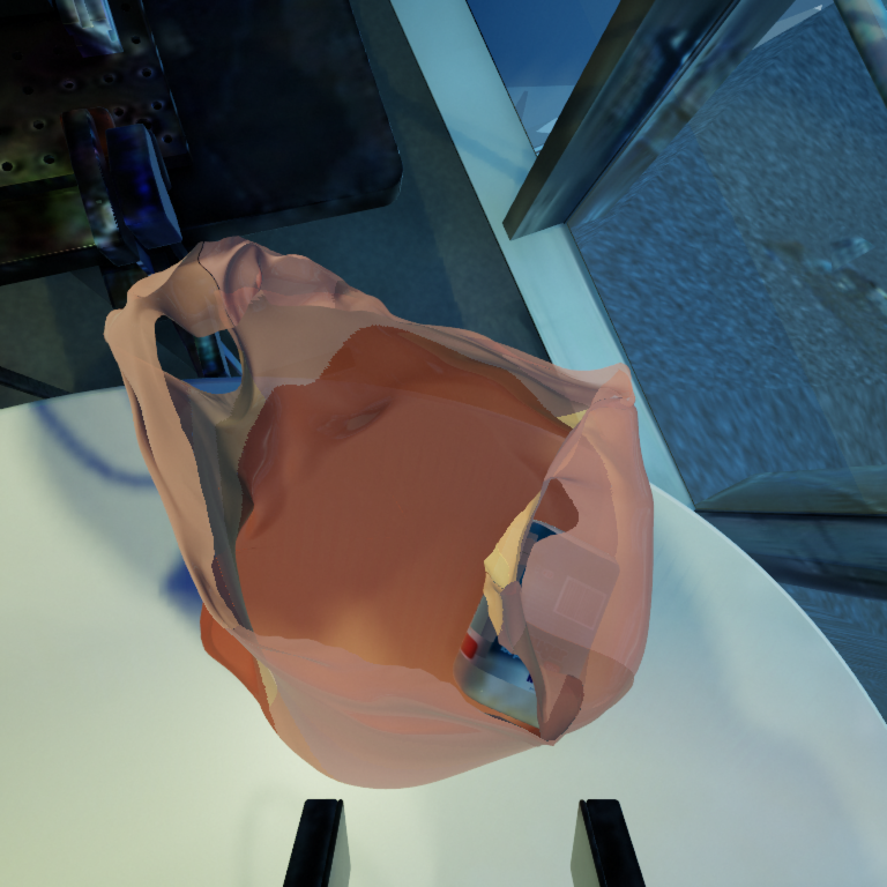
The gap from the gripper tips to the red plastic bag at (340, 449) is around 20.7 cm.
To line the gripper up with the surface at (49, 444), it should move 20.6 cm left and 1.3 cm up.
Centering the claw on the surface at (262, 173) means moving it 13.8 cm left and 15.9 cm up.
